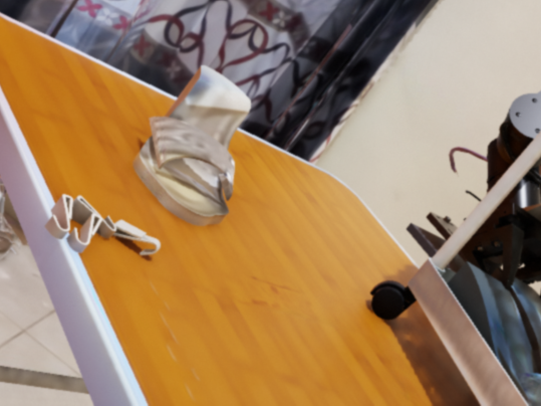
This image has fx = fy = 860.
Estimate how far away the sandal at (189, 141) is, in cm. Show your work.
True size ≈ 8.1 cm
Endpoints: (150, 127), (231, 157)
Size in the image = √((231 - 150)² + (157 - 127)²) = 86 px
Depth = focal length × true size / size in the image = 860 × 8.1 / 86 = 81.0 cm
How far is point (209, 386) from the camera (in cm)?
54.2
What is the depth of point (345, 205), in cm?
113.6
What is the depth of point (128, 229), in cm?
62.2
